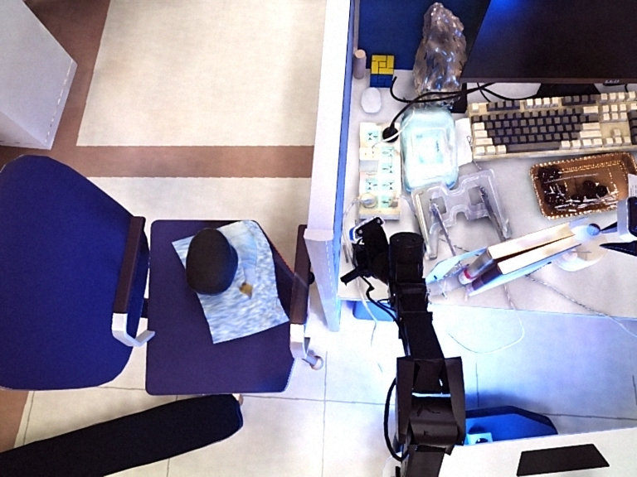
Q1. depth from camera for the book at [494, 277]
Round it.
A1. 80 centimeters

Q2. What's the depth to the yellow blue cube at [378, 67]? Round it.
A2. 111 centimeters

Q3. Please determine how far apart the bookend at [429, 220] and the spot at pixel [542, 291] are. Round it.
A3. 29 centimeters

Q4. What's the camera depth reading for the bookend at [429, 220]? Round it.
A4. 102 centimeters

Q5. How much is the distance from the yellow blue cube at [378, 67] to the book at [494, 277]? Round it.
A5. 60 centimeters

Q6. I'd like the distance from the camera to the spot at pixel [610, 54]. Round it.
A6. 86 centimeters

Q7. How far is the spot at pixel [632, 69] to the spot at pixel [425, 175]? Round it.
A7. 44 centimeters

